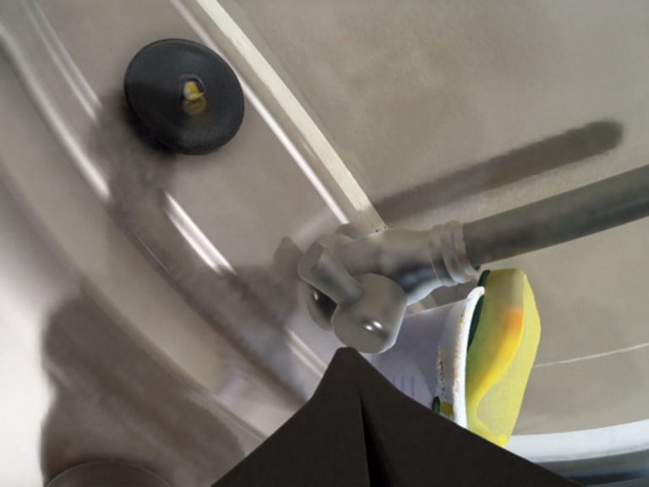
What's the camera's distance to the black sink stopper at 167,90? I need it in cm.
~11 centimeters
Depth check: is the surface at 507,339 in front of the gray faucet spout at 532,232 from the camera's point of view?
no
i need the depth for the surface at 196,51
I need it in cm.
~12 centimeters
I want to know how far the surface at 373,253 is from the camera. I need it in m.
~0.13 meters
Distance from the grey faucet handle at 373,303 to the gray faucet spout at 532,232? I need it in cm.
~6 centimeters
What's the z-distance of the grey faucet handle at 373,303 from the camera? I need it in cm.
~12 centimeters
